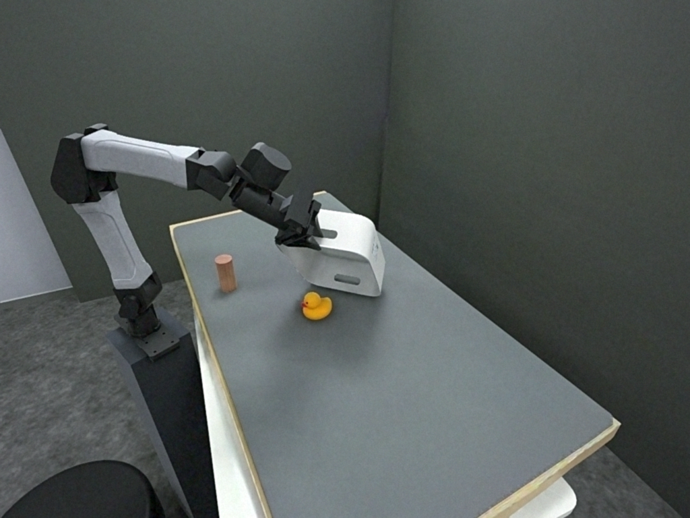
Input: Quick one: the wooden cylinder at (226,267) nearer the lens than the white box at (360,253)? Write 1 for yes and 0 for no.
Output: 0
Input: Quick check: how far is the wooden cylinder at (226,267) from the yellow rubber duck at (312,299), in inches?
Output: About 10.0 inches, straight-line.
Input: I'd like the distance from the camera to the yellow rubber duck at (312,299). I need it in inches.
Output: It's roughly 37.4 inches from the lens.
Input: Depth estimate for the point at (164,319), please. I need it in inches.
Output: I'd say 38.8 inches.
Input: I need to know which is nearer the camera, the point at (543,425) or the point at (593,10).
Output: I'd say the point at (543,425).
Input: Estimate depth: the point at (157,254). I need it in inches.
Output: Somewhere near 91.0 inches.
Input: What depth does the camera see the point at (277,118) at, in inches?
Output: The point at (277,118) sits about 87.3 inches away.
